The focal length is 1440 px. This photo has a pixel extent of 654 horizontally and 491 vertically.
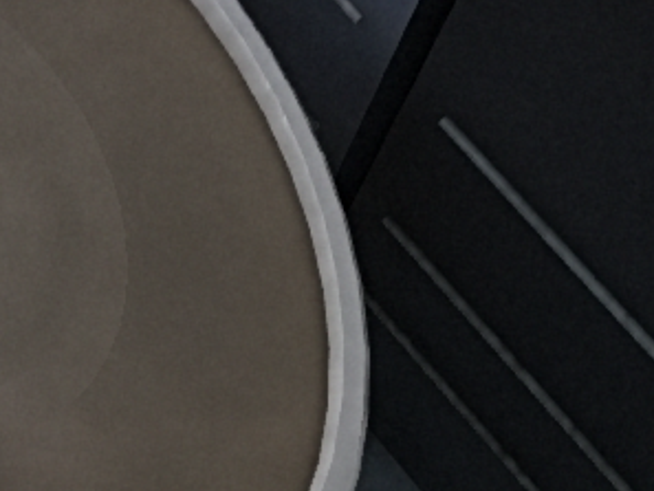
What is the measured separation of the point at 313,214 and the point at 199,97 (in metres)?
0.104

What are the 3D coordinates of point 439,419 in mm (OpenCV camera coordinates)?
(92, 144, 1212)

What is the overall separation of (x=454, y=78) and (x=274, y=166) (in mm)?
121

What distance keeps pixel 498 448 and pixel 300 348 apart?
1.194 ft

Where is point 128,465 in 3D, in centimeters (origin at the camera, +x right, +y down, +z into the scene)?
(-10.8, 12.0, 78.0)

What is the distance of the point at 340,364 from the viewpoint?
0.802 metres

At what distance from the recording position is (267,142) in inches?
34.08

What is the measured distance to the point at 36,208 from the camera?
32.38 inches

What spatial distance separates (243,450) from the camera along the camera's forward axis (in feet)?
2.609

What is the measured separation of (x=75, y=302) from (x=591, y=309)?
1.056ft

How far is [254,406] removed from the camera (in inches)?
31.72

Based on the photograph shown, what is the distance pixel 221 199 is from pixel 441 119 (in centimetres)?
15.4

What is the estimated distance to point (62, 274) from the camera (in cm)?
81.1

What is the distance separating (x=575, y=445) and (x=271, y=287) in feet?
1.037

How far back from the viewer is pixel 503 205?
92.4 cm

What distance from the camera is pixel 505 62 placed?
827mm

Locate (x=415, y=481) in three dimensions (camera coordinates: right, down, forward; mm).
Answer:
(80, 217, 1345)

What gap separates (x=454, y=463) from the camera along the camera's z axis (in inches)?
48.93
